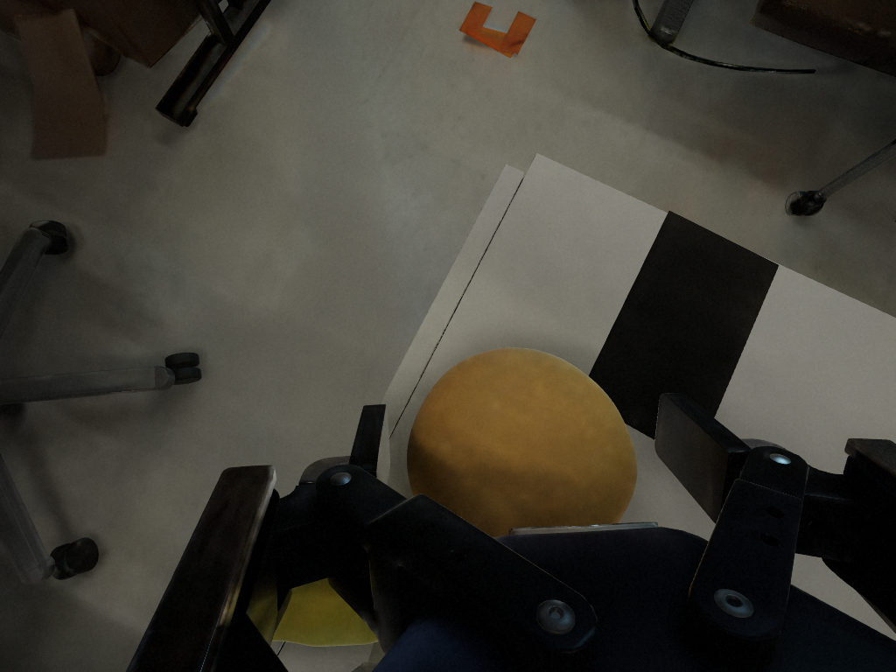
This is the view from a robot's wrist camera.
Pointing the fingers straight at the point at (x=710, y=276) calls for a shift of 8.3 centimetres to the right and 3.6 centimetres up.
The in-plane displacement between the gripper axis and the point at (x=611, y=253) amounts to 4.4 centimetres to the right and 4.5 centimetres up.
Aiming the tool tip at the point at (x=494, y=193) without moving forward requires 0.2 centimetres to the left and 6.7 centimetres up.
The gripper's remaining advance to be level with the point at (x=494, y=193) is 5.3 centimetres.
